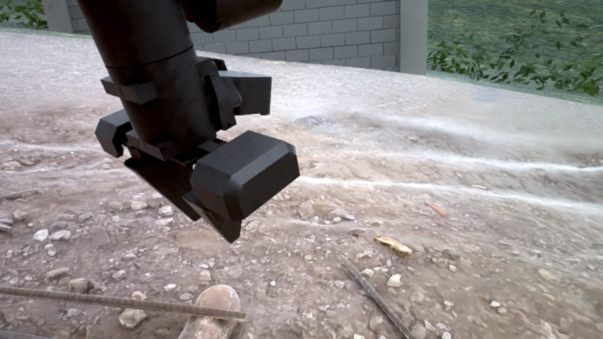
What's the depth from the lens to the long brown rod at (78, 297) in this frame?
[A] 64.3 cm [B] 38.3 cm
B

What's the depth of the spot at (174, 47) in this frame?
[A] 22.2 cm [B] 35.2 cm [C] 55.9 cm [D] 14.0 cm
A

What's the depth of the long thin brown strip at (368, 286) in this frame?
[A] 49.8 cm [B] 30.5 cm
A

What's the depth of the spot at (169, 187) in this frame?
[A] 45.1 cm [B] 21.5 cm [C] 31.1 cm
C

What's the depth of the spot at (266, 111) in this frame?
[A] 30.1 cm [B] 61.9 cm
A

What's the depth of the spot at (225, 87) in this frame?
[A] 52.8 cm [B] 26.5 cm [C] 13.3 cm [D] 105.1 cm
B

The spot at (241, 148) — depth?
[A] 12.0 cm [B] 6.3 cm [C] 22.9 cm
C

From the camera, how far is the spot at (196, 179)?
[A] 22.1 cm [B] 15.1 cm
A

